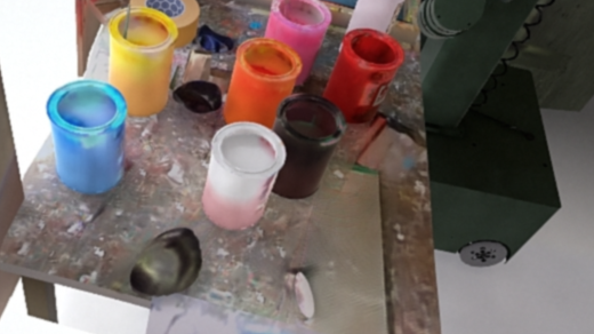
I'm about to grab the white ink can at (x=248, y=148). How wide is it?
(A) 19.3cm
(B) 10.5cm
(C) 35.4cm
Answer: B
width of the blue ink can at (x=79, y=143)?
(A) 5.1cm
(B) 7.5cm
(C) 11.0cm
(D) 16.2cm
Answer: C
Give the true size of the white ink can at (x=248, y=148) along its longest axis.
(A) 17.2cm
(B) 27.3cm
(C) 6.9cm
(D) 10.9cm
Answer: A
